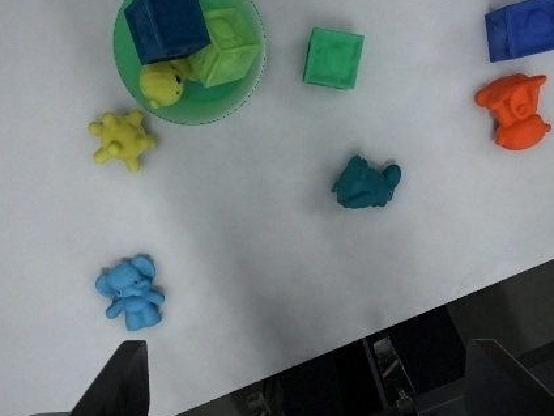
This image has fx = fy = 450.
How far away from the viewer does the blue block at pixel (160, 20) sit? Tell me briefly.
399 millimetres or so.
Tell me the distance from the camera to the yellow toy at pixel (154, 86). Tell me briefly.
I'd estimate 444 millimetres.
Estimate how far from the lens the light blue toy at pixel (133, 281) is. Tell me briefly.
550 millimetres or so.
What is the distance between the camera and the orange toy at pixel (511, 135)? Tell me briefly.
496 millimetres, roughly.
